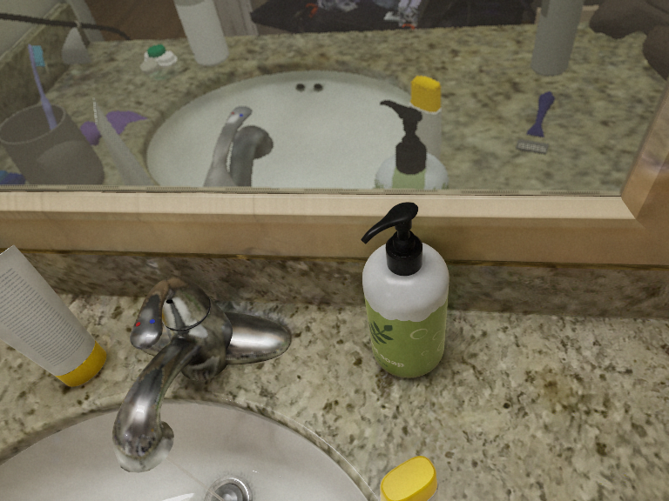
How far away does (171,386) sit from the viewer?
18.64 inches

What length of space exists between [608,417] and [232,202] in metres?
0.36

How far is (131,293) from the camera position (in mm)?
544

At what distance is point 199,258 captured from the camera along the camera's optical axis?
47.6cm

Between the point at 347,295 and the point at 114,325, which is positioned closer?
the point at 347,295

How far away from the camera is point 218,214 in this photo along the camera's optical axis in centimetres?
41.9

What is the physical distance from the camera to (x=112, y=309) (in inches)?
21.32

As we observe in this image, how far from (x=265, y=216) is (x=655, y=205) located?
292mm

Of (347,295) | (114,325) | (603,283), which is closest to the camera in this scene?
(603,283)

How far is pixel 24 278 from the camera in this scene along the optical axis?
1.335 feet

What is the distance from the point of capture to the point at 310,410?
17.31 inches

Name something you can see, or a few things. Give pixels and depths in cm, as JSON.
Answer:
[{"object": "white tube", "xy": [25, 294], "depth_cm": 41.0}, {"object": "tap", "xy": [176, 350], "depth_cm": 42.1}, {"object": "green soap bottle", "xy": [390, 305], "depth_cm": 36.3}]

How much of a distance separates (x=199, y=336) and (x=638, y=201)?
1.201 ft

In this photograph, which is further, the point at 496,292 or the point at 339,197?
the point at 496,292

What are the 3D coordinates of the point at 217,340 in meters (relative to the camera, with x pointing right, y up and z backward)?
(-0.106, -0.082, -0.459)

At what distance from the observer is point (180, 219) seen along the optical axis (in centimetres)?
43.1

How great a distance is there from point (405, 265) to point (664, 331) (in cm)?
27.1

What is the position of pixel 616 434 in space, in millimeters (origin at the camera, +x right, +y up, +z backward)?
(226, -148, -393)
